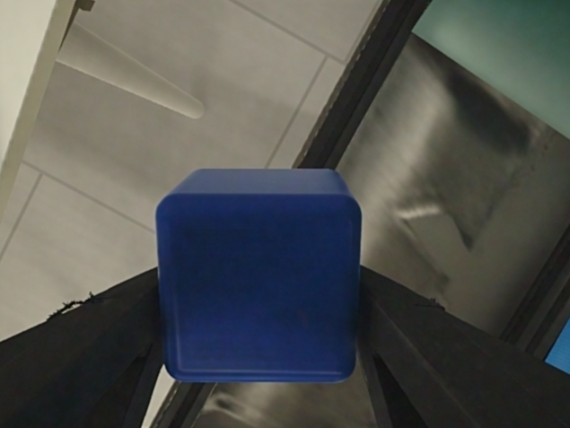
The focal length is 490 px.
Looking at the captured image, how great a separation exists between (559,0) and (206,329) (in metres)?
0.211

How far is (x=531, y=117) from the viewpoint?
0.304 m

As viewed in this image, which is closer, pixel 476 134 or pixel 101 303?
pixel 101 303

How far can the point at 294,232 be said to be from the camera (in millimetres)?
94

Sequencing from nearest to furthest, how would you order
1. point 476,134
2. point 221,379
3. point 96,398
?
1. point 96,398
2. point 221,379
3. point 476,134

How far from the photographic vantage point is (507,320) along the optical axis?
318mm

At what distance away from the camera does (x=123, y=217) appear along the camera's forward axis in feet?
3.458

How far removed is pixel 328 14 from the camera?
100.4cm

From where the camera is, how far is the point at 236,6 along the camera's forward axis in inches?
39.52

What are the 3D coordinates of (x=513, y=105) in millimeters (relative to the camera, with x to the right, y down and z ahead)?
(140, -67, 303)

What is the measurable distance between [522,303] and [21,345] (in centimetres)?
30.4

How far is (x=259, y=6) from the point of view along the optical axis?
100.3 centimetres

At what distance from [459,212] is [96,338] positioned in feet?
0.886

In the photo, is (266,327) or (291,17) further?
(291,17)

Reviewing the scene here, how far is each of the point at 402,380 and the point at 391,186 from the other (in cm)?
23.3

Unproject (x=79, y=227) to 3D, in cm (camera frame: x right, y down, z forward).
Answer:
(-43.9, 2.9, 105.7)

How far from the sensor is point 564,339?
31.1 centimetres
